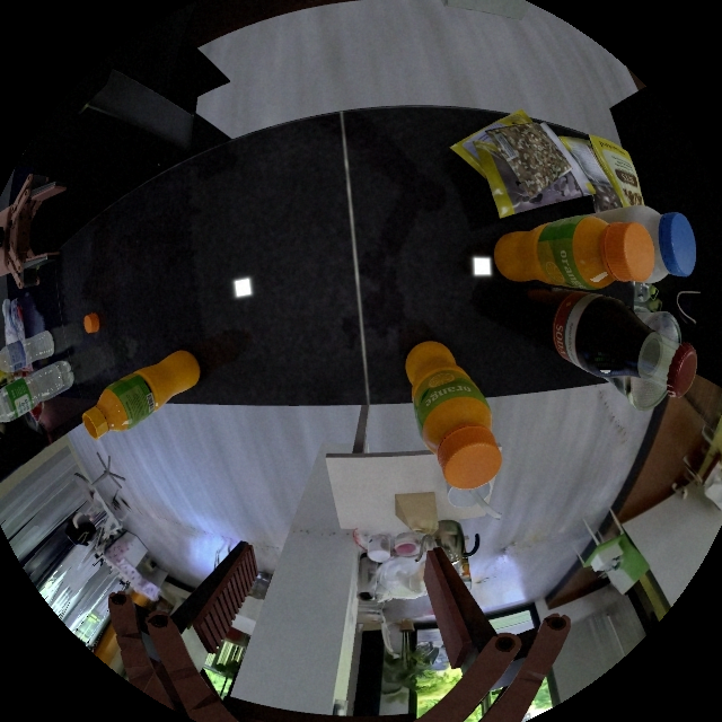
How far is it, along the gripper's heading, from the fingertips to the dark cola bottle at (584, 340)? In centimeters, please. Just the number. 1
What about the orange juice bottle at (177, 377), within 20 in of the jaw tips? Yes
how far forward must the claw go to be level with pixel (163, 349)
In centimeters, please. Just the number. 18
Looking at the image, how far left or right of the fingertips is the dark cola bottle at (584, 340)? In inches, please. 6 right
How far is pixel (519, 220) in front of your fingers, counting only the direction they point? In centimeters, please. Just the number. 9
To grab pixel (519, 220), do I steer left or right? right
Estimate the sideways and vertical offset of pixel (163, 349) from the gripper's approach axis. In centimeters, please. 25 left, 12 up
